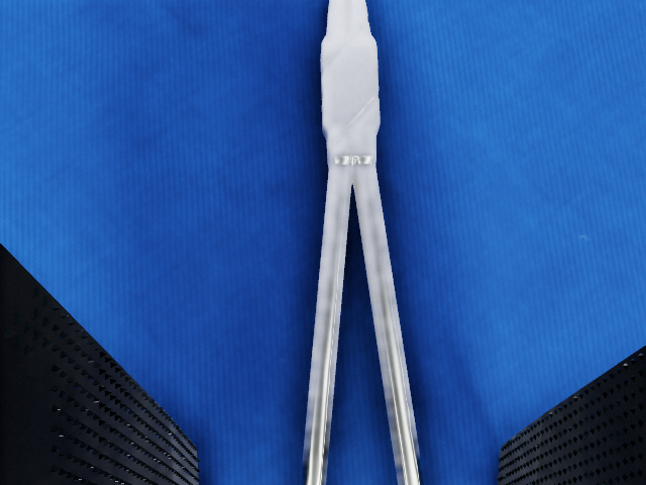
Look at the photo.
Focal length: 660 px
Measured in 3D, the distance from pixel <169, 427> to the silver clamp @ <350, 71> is 6.1 centimeters.
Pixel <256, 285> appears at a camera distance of 10.5 centimeters.
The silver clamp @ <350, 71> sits 10.7 centimeters from the camera.
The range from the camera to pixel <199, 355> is 10.3 centimeters.
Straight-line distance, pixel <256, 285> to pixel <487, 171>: 4.2 centimeters.
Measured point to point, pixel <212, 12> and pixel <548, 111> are 6.0 centimeters apart.
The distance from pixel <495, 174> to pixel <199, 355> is 5.6 centimeters.
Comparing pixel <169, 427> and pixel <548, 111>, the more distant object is pixel <548, 111>.
